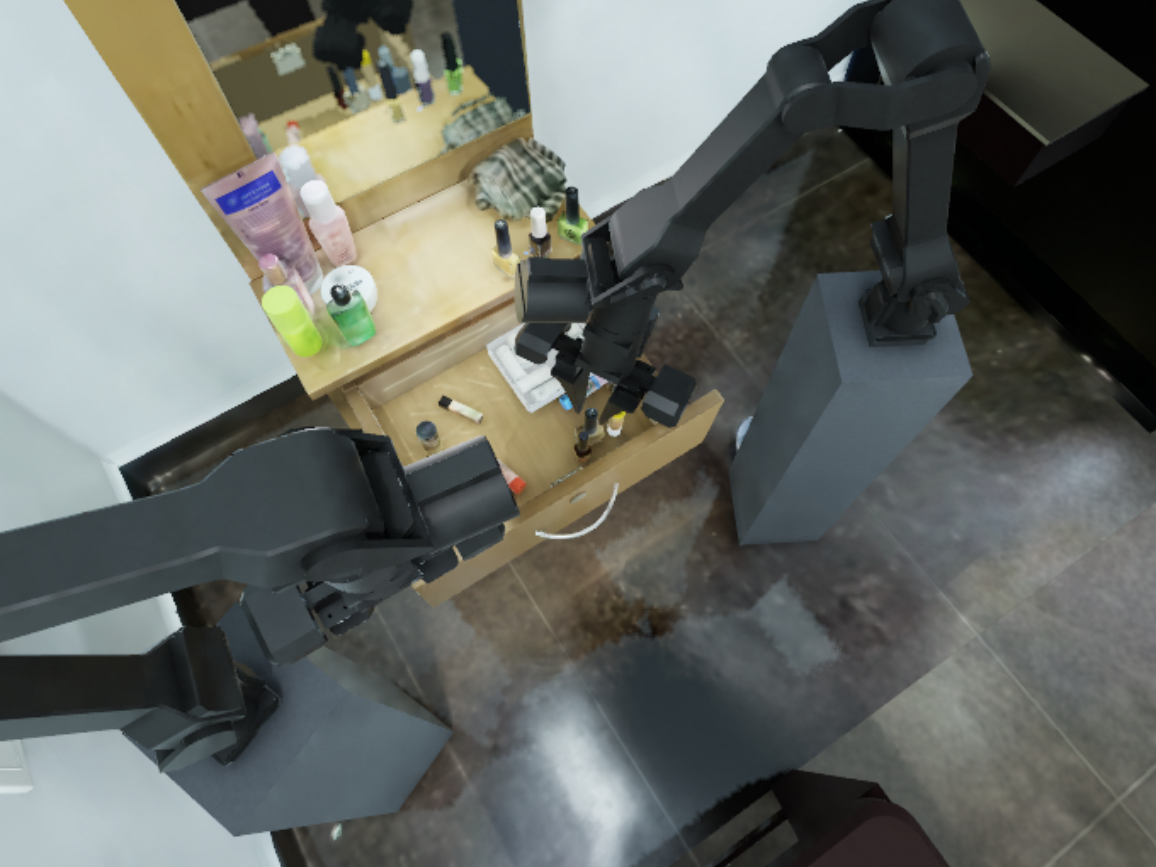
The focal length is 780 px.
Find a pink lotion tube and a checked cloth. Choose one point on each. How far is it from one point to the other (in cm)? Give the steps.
Pink lotion tube: pixel (254, 213), depth ~ 76.5 cm
Checked cloth: pixel (512, 170), depth ~ 92.1 cm
Difference across the image ~ 25.6 cm
Depth difference = 92.1 - 76.5 = 15.6 cm
Total distance = sqrt(difference across the image**2 + depth difference**2) = sqrt(25.6**2 + 15.6**2) = 30.0 cm
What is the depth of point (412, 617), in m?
1.34
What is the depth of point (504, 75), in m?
0.86
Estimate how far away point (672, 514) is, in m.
1.42
